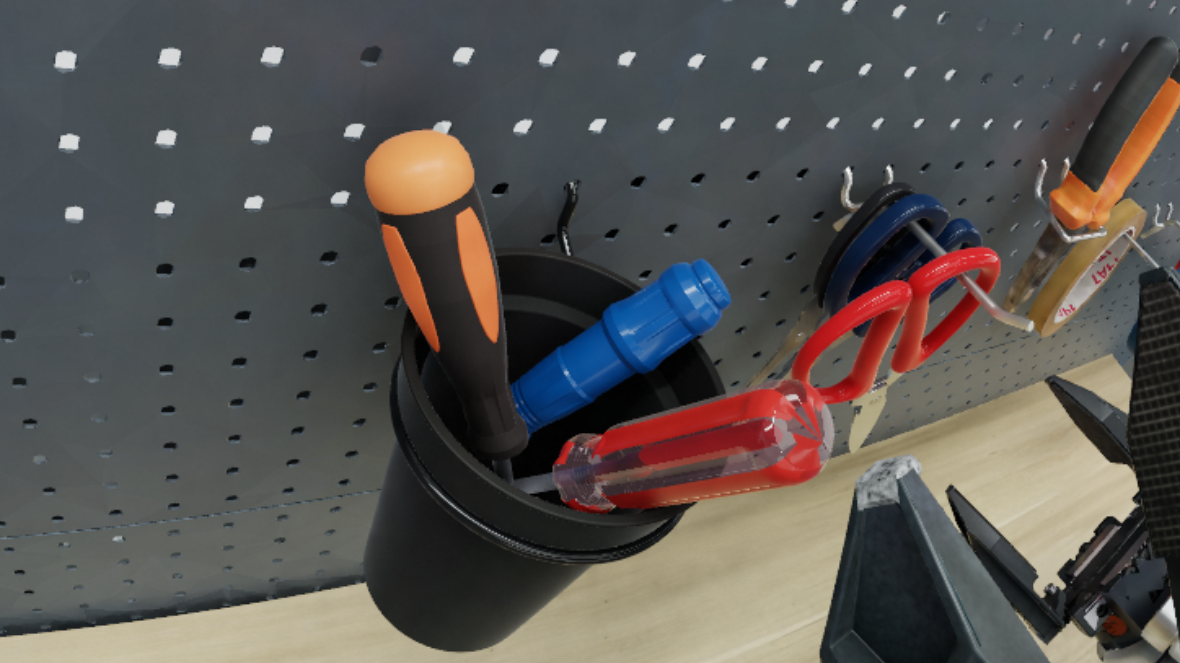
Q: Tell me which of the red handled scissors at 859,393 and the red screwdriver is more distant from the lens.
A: the red handled scissors
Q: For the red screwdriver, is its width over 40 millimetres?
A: nope
